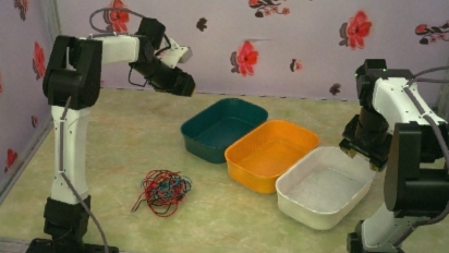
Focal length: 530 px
The orange box at 255,169 is approximately 0.14 m in width.
Of the pair the dark teal box at 210,122 and the white box at 310,190, the one farther out is the dark teal box.
